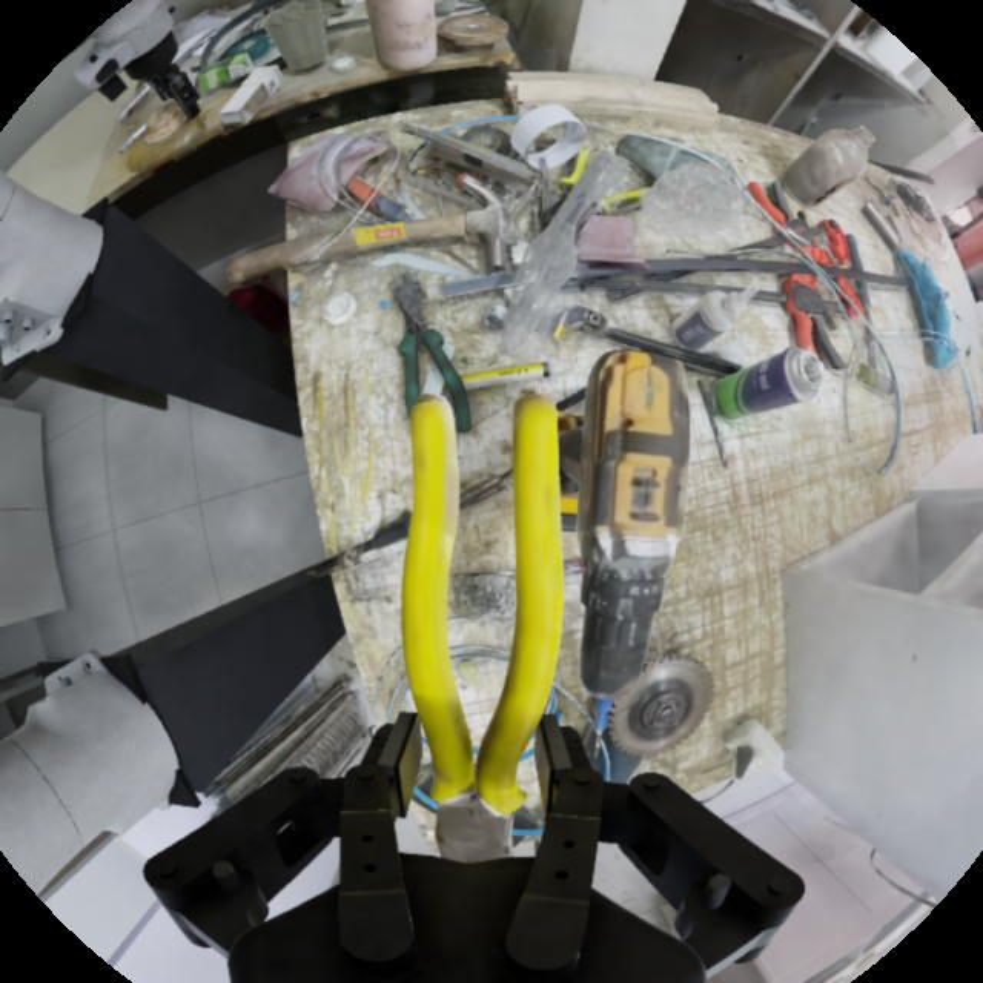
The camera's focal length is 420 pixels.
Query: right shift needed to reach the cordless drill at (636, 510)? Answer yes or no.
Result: Yes.
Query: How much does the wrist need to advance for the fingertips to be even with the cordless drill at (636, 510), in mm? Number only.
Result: 69
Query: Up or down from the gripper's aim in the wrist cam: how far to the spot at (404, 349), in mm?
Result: 230 up
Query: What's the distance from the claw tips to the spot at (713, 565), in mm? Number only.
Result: 382
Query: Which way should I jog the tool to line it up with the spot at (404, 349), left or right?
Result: left
